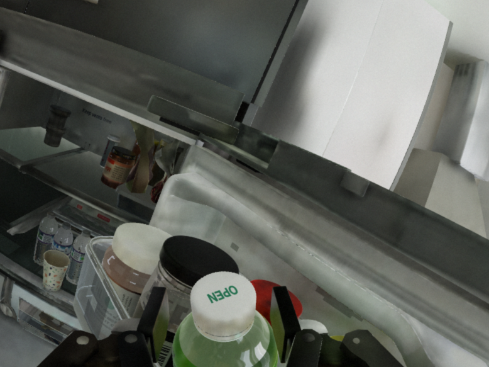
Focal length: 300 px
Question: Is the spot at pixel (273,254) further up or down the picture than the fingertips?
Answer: The spot at pixel (273,254) is further up in the picture.

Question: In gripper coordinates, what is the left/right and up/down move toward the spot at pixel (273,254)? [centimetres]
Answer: It's 6.4 centimetres to the right and 7.7 centimetres down.

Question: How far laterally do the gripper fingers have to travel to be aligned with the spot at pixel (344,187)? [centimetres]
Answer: My estimate is 10.6 centimetres to the right.

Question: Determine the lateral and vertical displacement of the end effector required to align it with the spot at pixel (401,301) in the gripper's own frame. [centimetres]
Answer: The sideways and vertical offset from the gripper's axis to the spot at pixel (401,301) is 13.2 centimetres to the right and 3.5 centimetres down.

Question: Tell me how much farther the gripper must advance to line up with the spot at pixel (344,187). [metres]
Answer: The spot at pixel (344,187) is 0.101 metres ahead.

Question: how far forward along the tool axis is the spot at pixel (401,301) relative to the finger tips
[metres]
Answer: 0.021 metres in the pointing direction.

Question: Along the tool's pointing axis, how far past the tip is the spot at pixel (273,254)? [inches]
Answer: That'd be 7.6 inches.

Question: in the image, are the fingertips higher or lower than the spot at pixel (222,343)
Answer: The fingertips are higher in the image.

